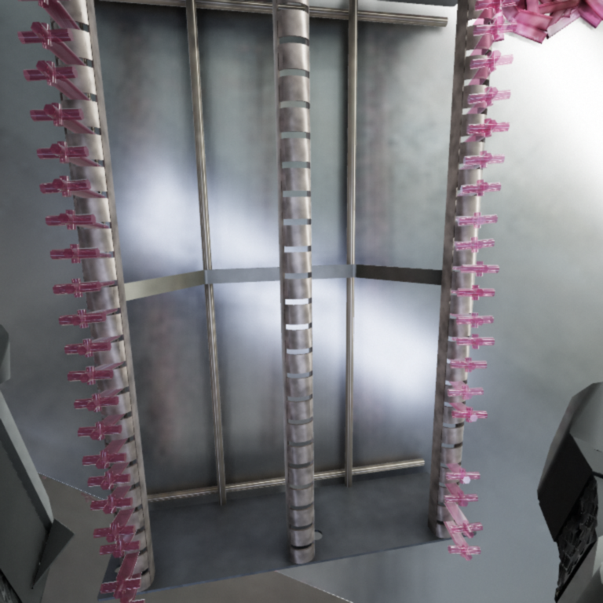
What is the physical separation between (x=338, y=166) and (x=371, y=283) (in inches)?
2.99

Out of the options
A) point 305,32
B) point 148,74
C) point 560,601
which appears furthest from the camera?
point 148,74

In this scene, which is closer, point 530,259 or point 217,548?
point 217,548

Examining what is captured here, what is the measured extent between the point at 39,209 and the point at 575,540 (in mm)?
256

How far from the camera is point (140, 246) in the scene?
22.9 cm

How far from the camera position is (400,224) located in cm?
25.6

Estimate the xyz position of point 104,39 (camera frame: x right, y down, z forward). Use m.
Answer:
(-0.102, -0.135, 0.206)

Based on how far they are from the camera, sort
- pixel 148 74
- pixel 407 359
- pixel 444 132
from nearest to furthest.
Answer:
pixel 148 74 < pixel 444 132 < pixel 407 359

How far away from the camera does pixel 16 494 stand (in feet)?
0.271

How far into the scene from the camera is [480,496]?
0.313 metres

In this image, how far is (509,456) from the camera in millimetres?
310

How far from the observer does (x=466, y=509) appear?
0.313 m

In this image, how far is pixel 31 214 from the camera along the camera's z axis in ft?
0.707

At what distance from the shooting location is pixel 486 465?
30.8 centimetres

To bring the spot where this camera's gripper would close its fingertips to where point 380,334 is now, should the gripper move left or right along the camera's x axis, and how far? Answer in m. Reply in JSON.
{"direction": "right", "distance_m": 0.054}

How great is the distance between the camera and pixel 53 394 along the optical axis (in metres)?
0.236

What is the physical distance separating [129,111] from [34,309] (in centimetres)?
12.1

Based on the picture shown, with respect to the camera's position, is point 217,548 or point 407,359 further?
point 407,359

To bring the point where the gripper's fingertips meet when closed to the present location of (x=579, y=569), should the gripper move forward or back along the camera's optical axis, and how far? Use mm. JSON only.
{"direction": "back", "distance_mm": 46}

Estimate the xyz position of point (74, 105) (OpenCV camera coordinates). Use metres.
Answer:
(-0.087, -0.075, 0.154)

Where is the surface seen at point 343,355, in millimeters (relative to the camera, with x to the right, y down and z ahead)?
(28, 36, 267)

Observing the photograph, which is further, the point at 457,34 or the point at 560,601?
the point at 457,34

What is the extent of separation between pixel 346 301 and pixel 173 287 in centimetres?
10.4

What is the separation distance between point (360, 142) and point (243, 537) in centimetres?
24.4

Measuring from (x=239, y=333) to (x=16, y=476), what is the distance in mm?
169

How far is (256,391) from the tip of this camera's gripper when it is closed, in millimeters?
156

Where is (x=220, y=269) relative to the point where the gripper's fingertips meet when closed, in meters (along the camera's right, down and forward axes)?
(-0.045, -0.037, 0.116)
